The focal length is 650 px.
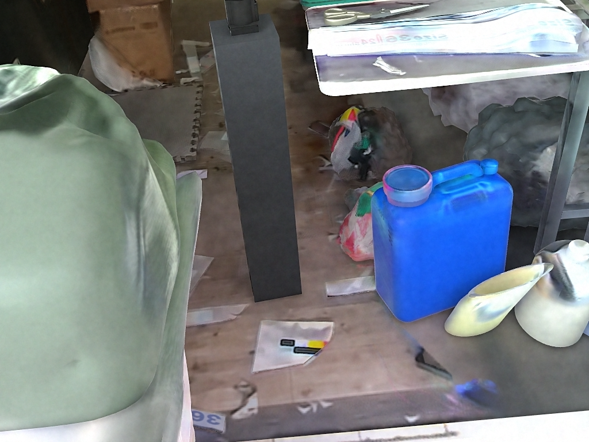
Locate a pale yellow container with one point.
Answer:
(475,307)

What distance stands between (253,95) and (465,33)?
1.555 feet

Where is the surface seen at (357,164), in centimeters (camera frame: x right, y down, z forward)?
(22.1, -19.8, 226.2)

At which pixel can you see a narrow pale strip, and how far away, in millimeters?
[191,320], 1836 millimeters

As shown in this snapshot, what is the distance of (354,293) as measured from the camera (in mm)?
1868

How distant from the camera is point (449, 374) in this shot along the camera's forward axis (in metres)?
1.636

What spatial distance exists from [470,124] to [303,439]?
1.372m

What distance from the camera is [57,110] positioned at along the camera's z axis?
2.826ft

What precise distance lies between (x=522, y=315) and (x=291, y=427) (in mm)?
679

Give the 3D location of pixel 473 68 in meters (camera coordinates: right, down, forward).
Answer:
(0.339, -0.289, 1.221)

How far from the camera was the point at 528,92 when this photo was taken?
2.245m

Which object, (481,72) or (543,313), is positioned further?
(543,313)

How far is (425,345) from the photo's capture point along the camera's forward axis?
1713 millimetres

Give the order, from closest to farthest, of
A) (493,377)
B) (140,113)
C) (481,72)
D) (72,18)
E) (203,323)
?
(481,72), (493,377), (203,323), (140,113), (72,18)

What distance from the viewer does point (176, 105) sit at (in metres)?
2.785

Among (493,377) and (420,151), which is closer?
(493,377)

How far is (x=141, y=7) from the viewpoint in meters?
2.743

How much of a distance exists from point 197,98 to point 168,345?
2.113 m

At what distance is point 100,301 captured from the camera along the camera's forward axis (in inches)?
25.94
